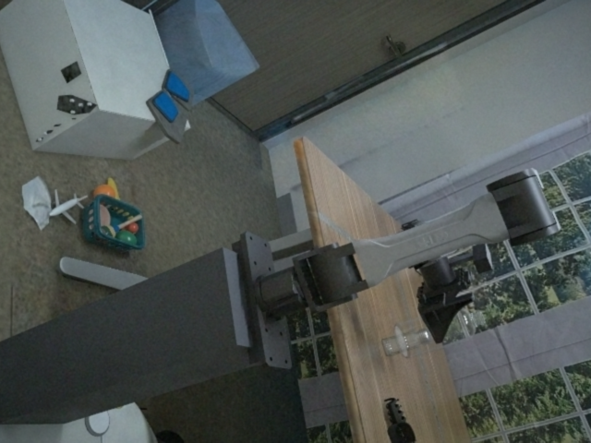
Query: Tell me the distance from the viewpoint to the toy plane at (57, 210). Tell me briefly.
Result: 5.4 feet or so.
Query: am i right that the white paper at (37, 198) is further from camera than the basket at (134, 212)
Result: No.
Query: Which one is deeper in the image, the large white box at (71, 71) or the black hair clip at (401, 431)? Tell me briefly.
Result: The large white box is further away.
Query: What's the camera depth reading for the point at (321, 428)? Tell me briefly.
Result: The point at (321, 428) sits about 5.8 feet away.
Query: What is the Euclidean distance between the large white box at (71, 71) and the white paper at (37, 198)? Tell me briefly.
Result: About 1.3 feet, straight-line.
